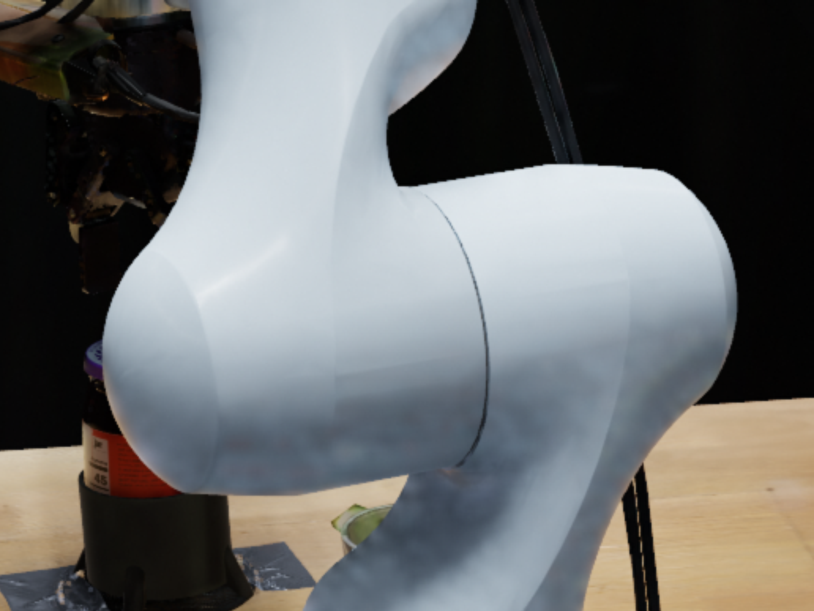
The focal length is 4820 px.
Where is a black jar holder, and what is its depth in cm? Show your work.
Location: (152, 547)
Opposite edges: (83, 546), (236, 557)
Apparent span = sqrt((236 - 83)^2 + (557 - 546)^2) = 153 px
Physical span ≈ 8.2 cm
Depth = focal length * physical span / apparent span = 4820 * 8.2 / 153 = 258.3 cm
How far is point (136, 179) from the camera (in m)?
2.508
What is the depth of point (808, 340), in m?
3.119
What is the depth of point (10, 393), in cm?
306.2
